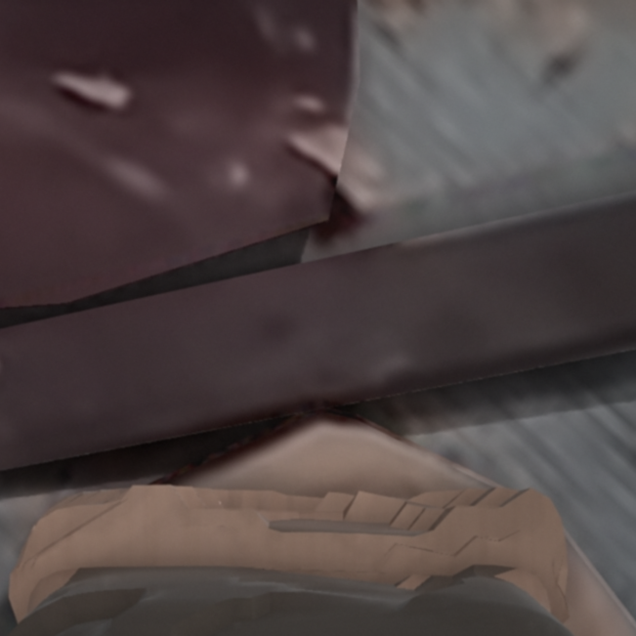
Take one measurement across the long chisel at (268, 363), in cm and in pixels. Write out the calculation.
Real size ≈ 2.2 cm
Opposite edges: (249, 274), (280, 417)
Size in the image = sqrt((280 - 249)^2 + (417 - 274)^2) = 146 px
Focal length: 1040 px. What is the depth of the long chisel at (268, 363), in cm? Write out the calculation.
Depth = focal length * real size / size in the image = 1040 * 2.2 / 146 = 15.7 cm
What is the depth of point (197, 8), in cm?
16.7
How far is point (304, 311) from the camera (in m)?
0.155
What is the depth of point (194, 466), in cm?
15.2
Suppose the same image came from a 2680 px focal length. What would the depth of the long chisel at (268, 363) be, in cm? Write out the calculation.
Depth = focal length * real size / size in the image = 2680 * 2.2 / 146 = 40.4 cm
